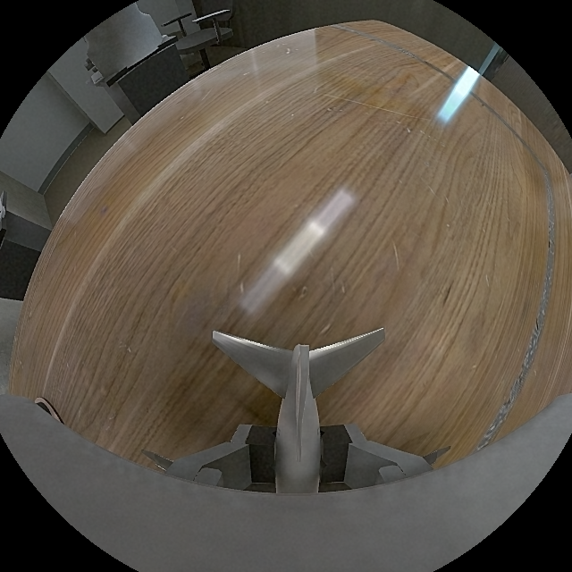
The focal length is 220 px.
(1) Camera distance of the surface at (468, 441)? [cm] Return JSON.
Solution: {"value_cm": 10.4}
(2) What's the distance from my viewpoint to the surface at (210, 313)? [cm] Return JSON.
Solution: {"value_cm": 12.5}
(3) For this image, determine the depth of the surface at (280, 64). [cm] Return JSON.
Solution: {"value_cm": 16.3}
